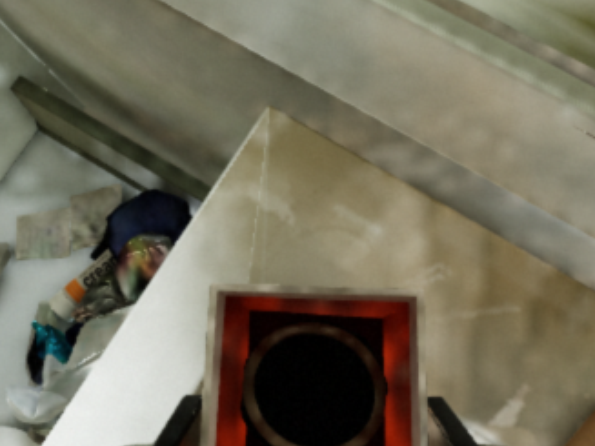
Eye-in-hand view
### Depth reading at the point at 239,139? I need it in cm. Leave out the unit.
38.7

### From the camera, how far is the beige-grey sachet located at 82,212? I need it in cm. Leave out the unit.
54.5

### in the picture how much farther away the point at 313,228 is than the dark ring located at 368,435
I need it in cm. Leave out the unit.
8.5

